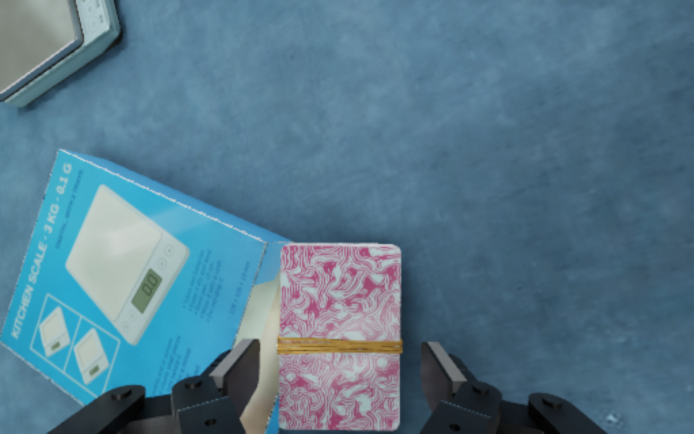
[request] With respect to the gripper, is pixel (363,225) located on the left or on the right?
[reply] Right, judging by the image.
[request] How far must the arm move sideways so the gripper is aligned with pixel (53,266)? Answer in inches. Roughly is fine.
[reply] That's 7 inches to the left.
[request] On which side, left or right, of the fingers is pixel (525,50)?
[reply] Going by the photo, right.
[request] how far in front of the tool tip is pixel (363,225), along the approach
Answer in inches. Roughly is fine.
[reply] It's 1 inch.
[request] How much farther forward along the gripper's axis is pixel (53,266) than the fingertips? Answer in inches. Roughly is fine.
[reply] Around 2 inches to go.
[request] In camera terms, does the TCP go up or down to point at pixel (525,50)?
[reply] Shift up, then it points at pixel (525,50).
